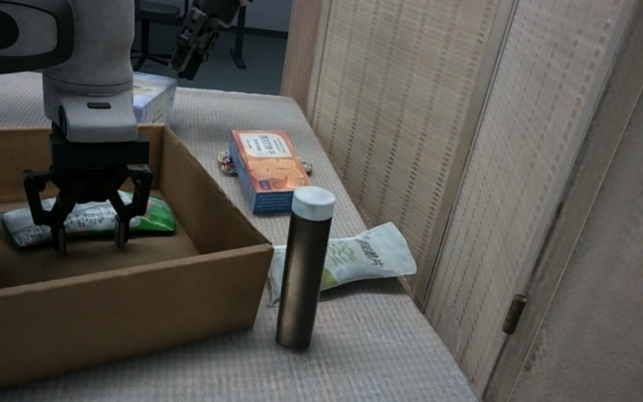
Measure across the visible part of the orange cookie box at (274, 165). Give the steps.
Real size: about 10.6 cm
Edge pixels: (240, 179), (298, 157)
Apparent size = sqrt((298 - 240)^2 + (179 - 157)^2) = 62 px
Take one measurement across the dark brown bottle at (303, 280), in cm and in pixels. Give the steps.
Real size: about 3.9 cm
Edge pixels: (282, 277), (320, 283)
Apparent size = sqrt((320 - 282)^2 + (283 - 277)^2) = 38 px
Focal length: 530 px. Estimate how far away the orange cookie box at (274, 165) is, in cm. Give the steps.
Distance from the camera = focal length * real size / apparent size = 530 * 10.6 / 62 = 90.6 cm
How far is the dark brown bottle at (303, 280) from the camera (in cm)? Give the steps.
Distance from the camera = focal length * real size / apparent size = 530 * 3.9 / 38 = 54.4 cm
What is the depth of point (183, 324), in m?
0.528
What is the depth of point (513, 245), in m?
0.582
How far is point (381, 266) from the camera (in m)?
0.678
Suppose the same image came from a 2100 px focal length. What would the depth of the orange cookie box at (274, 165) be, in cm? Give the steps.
Distance from the camera = focal length * real size / apparent size = 2100 * 10.6 / 62 = 359.0 cm
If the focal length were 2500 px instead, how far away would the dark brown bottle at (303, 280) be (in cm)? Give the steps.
Distance from the camera = focal length * real size / apparent size = 2500 * 3.9 / 38 = 256.6 cm
